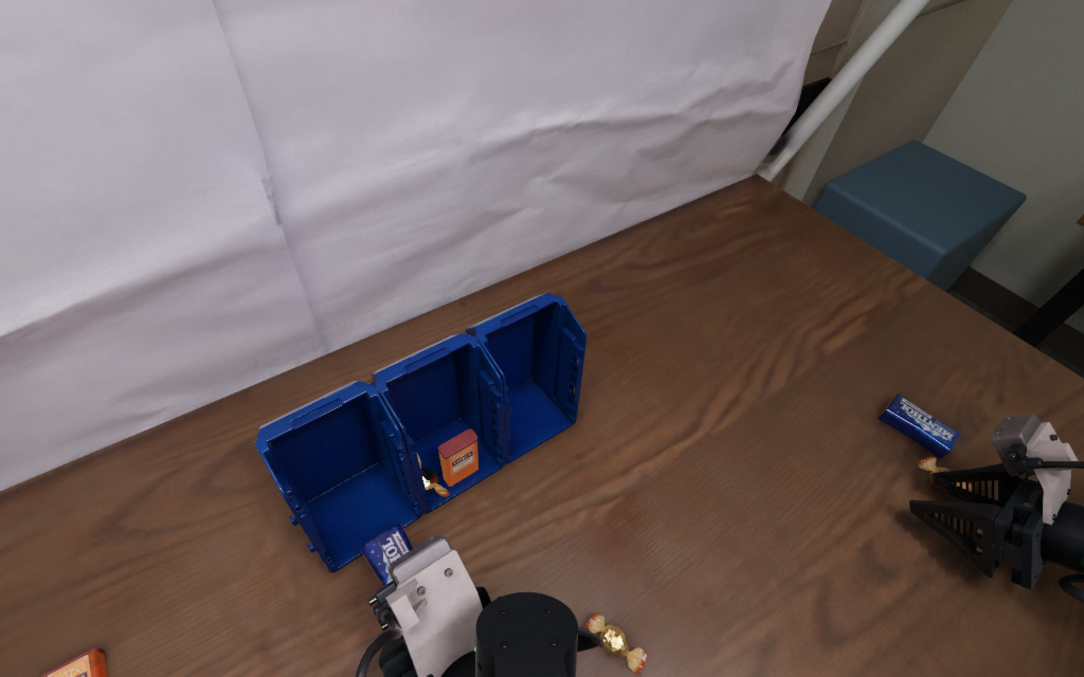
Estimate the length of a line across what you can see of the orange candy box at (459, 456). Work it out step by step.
Actual size ≈ 4.3 cm
Edges: (441, 468), (477, 446)
Size in pixels = √((477 - 441)² + (468 - 446)²) = 42 px
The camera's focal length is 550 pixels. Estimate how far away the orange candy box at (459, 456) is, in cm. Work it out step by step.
Depth = focal length × actual size / size in pixels = 550 × 4.3 / 42 = 56.3 cm
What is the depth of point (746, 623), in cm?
51.9
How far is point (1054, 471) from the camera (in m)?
0.470
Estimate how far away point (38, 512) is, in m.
0.539
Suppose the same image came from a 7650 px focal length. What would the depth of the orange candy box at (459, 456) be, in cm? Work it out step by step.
Depth = focal length × actual size / size in pixels = 7650 × 4.3 / 42 = 783.2 cm
